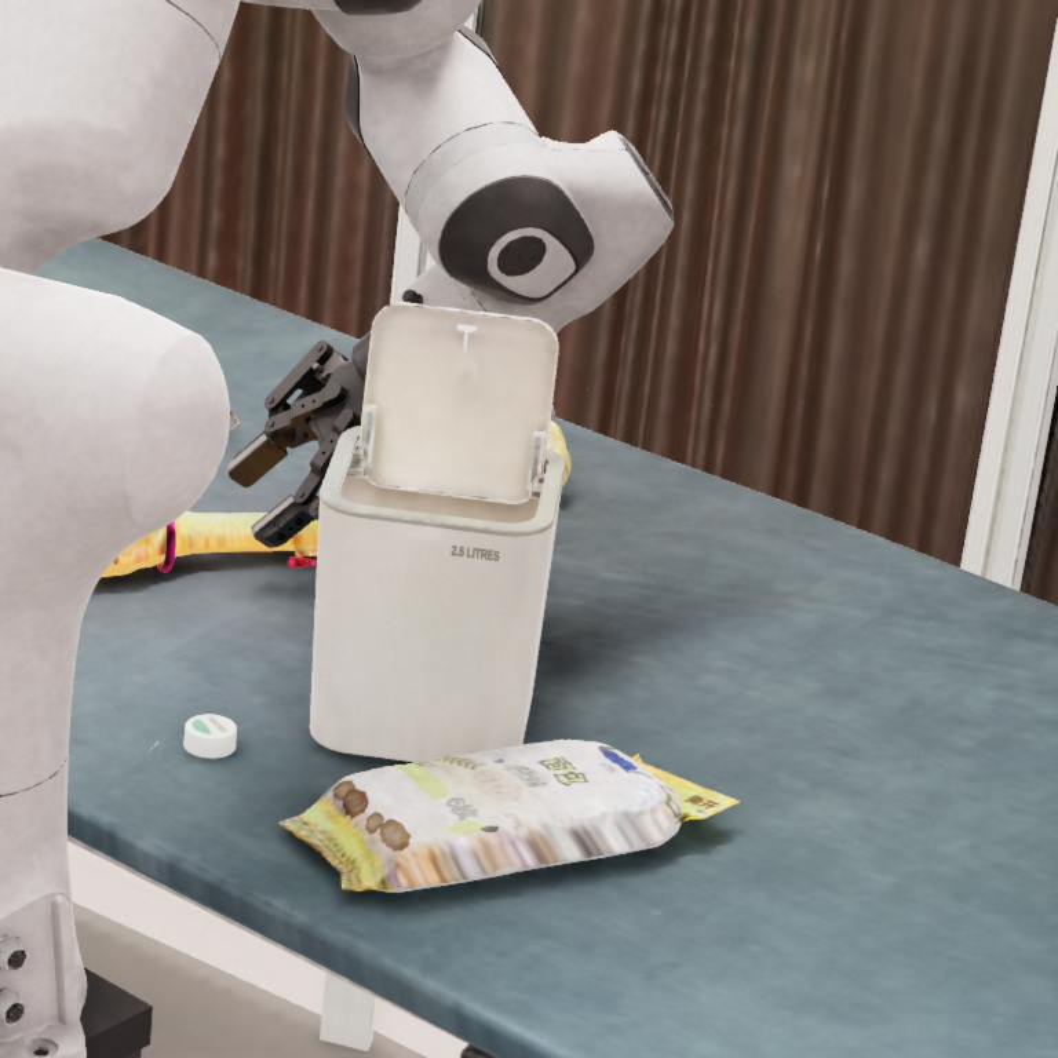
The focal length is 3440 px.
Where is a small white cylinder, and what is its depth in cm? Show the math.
Pixel: (203, 734)
Opposite edges: (184, 736), (236, 736)
Span in pixels = 236 - 184 = 52 px
Real span ≈ 3.1 cm
Distance from the camera = focal length * real span / span in pixels = 3440 * 3.1 / 52 = 205.1 cm
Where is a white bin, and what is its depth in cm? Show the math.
Pixel: (422, 623)
Opposite edges: (405, 760), (464, 310)
Span in pixels = sqrt((464 - 405)^2 + (760 - 310)^2) = 454 px
Real span ≈ 27.2 cm
Distance from the camera = focal length * real span / span in pixels = 3440 * 27.2 / 454 = 206.1 cm
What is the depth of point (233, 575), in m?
2.27
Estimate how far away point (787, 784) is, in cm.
207.4
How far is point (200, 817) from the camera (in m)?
1.97
